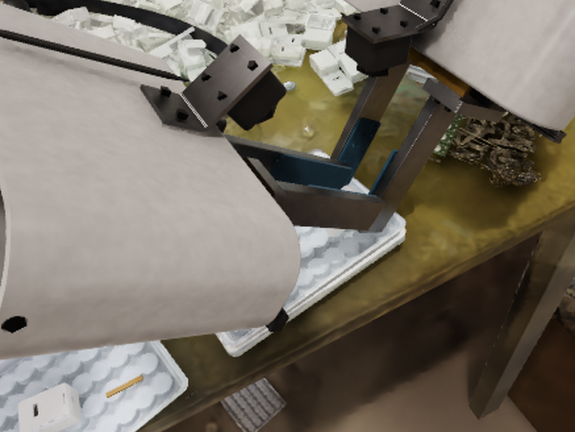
> What is the direct line distance between the white plastic case near (x=51, y=405) and the tangled strips near (x=454, y=125)? Spell it out.
three hundred eight millimetres
> How far does the tangled strips near (x=454, y=125) lie from the point of view of this shot? Spell it out.
three hundred sixty-one millimetres
> Given the point at (x=207, y=24) and the white plastic case near (x=51, y=405), return the one farther from the camera.
the point at (x=207, y=24)
> What distance is the point at (x=141, y=167) from the camera at? Spell it out.
one hundred fifty-one millimetres
> Range to the point at (x=137, y=107)? Spell it out.
one hundred eighty-six millimetres
> Camera-to-point at (x=59, y=208) range? Spell it out.
one hundred eighteen millimetres
> How far is the point at (x=399, y=322) from where the picture was taken? Spell it out.
one thousand forty-four millimetres
